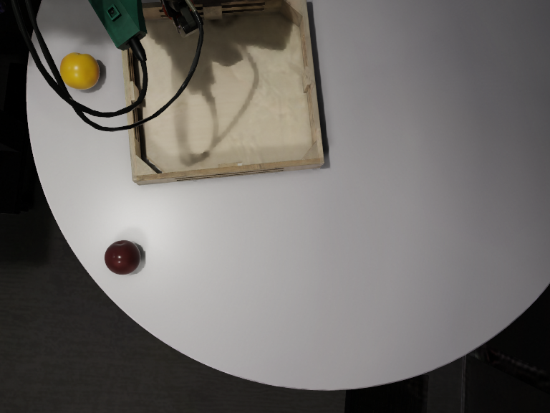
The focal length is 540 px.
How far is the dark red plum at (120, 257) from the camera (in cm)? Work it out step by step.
Physical size ~ 5.3 cm
Opposite edges: (104, 257), (140, 257)
Size in the image = 140 - 104 = 36 px
Distance from the camera = focal length * physical size / size in the image = 540 * 5.3 / 36 = 79.5 cm
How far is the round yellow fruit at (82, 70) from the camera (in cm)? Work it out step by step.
Physical size ~ 5.9 cm
Opposite edges: (60, 70), (99, 70)
Size in the image = 99 - 60 = 39 px
Distance from the camera = focal length * physical size / size in the image = 540 * 5.9 / 39 = 81.7 cm
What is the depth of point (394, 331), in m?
0.892
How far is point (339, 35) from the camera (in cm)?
92.6
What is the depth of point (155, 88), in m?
0.892
